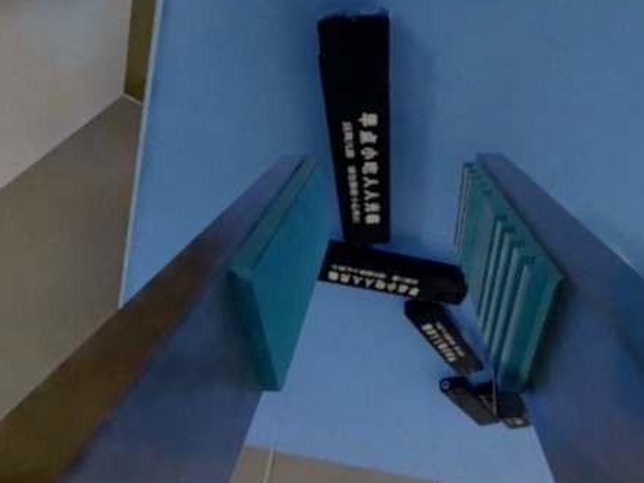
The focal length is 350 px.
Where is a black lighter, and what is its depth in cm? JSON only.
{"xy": [362, 98], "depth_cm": 10.1}
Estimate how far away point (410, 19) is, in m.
0.097
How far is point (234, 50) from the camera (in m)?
0.104
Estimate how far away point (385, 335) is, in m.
0.218
